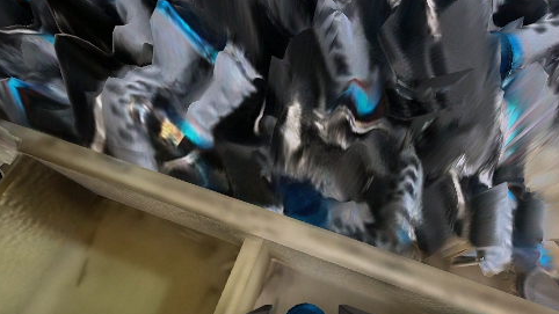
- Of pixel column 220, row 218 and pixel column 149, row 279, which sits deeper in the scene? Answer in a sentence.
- Of the pair pixel column 220, row 218 and pixel column 149, row 279, the one farther out is pixel column 149, row 279.
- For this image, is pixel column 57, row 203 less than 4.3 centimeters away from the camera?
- No
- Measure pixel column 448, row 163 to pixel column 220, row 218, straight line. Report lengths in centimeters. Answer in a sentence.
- The real-world distance between pixel column 448, row 163 and pixel column 220, row 218 is approximately 7.3 centimeters.
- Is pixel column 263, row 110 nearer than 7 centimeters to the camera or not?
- No
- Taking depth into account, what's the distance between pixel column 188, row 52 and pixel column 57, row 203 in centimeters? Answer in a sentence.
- From pixel column 188, row 52 to pixel column 57, row 203 it is 7.0 centimeters.
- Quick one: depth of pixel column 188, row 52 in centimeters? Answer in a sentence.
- Looking through the camera, pixel column 188, row 52 is about 8.9 centimeters away.
